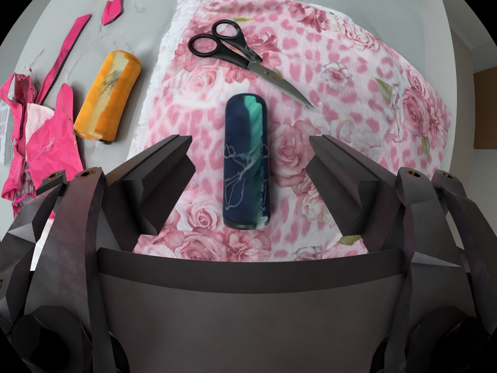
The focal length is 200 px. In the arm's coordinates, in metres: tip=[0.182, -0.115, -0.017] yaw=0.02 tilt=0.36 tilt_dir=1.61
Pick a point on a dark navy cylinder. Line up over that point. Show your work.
Dark navy cylinder: pixel (247, 166)
Where the gripper would land: (250, 151)
Offset right in the picture ≈ -0.003 m
Offset up in the picture ≈ -0.010 m
Picture right, in the arm's axes = (cos(yaw), sin(yaw)) = (cos(0.02), sin(0.02)) = (1.000, 0.020)
Picture up, in the arm's axes = (-sin(yaw), cos(yaw)) = (-0.020, 1.000)
Move = offset right × picture right + offset up × picture up = -0.003 × (1.000, 0.020) + (-0.010) × (-0.020, 1.000) = (-0.003, -0.010) m
Goal = tip + move = (0.182, -0.115) + (-0.003, -0.010) = (0.179, -0.125) m
Distance to move = √((-0.003)² + (-0.010)²) = 0.010 m
Lined up before moving (within 0.02 m)? 0.010 < 0.02, so yes
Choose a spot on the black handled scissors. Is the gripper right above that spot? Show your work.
Black handled scissors: pixel (262, 72)
Where the gripper would land: (250, 151)
Offset right in the picture ≈ 0.010 m
Offset up in the picture ≈ 0.078 m
Picture right, in the arm's axes = (cos(yaw), sin(yaw)) = (cos(0.02), sin(0.02)) = (1.000, 0.020)
Picture up, in the arm's axes = (-sin(yaw), cos(yaw)) = (-0.020, 1.000)
Move = offset right × picture right + offset up × picture up = 0.010 × (1.000, 0.020) + 0.078 × (-0.020, 1.000) = (0.008, 0.078) m
Goal = tip + move = (0.182, -0.115) + (0.008, 0.078) = (0.190, -0.037) m
Distance to move = √(0.008² + 0.078²) = 0.078 m
Lined up (within 0.02 m)? 0.078 ≥ 0.02, so no
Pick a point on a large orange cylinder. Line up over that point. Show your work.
Large orange cylinder: pixel (116, 72)
Where the gripper would land: (250, 151)
Offset right in the picture ≈ -0.125 m
Offset up in the picture ≈ 0.082 m
Picture right, in the arm's axes = (cos(yaw), sin(yaw)) = (cos(0.02), sin(0.02)) = (1.000, 0.020)
Picture up, in the arm's axes = (-sin(yaw), cos(yaw)) = (-0.020, 1.000)
Move = offset right × picture right + offset up × picture up = -0.125 × (1.000, 0.020) + 0.082 × (-0.020, 1.000) = (-0.127, 0.080) m
Goal = tip + move = (0.182, -0.115) + (-0.127, 0.080) = (0.055, -0.035) m
Distance to move = √((-0.127)² + 0.080²) = 0.150 m
Lined up before moving (within 0.02 m)? 0.150 ≥ 0.02, so no
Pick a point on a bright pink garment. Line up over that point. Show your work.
Bright pink garment: pixel (37, 126)
Where the gripper would land: (250, 151)
Offset right in the picture ≈ -0.331 m
Offset up in the picture ≈ 0.063 m
Picture right, in the arm's axes = (cos(yaw), sin(yaw)) = (cos(0.02), sin(0.02)) = (1.000, 0.020)
Picture up, in the arm's axes = (-sin(yaw), cos(yaw)) = (-0.020, 1.000)
Move = offset right × picture right + offset up × picture up = -0.331 × (1.000, 0.020) + 0.063 × (-0.020, 1.000) = (-0.332, 0.056) m
Goal = tip + move = (0.182, -0.115) + (-0.332, 0.056) = (-0.150, -0.059) m
Distance to move = √((-0.332)² + 0.056²) = 0.337 m
Lined up before moving (within 0.02 m)? 0.337 ≥ 0.02, so no
